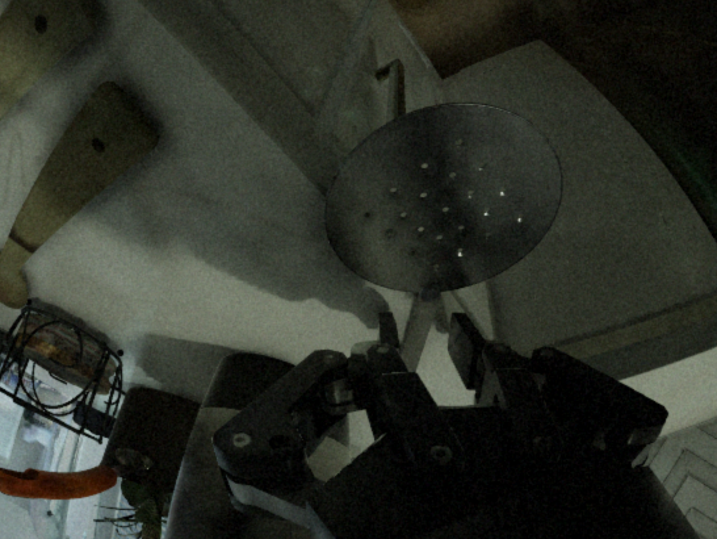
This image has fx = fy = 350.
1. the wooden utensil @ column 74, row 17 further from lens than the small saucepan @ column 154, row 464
no
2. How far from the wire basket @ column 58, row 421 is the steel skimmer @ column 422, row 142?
28.2 cm
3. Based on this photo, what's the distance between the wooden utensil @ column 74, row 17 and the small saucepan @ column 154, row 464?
37.7 cm
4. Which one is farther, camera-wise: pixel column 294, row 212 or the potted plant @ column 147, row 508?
the potted plant @ column 147, row 508
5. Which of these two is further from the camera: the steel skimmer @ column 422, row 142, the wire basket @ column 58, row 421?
the wire basket
